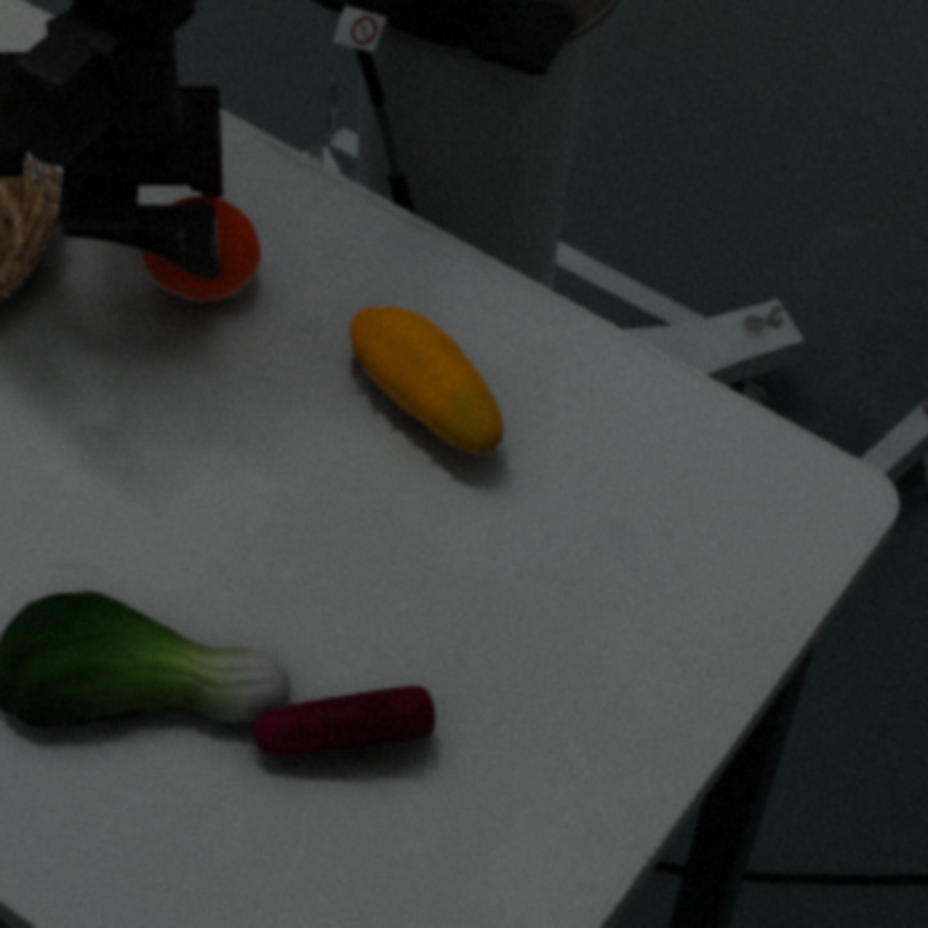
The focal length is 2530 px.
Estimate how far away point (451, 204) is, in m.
2.14
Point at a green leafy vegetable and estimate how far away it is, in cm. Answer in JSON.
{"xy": [105, 675], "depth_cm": 154.1}
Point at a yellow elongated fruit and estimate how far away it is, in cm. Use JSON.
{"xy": [431, 365], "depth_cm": 167.8}
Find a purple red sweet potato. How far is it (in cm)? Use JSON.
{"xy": [308, 727], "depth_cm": 152.9}
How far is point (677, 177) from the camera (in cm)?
290.6
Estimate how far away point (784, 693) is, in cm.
183.1
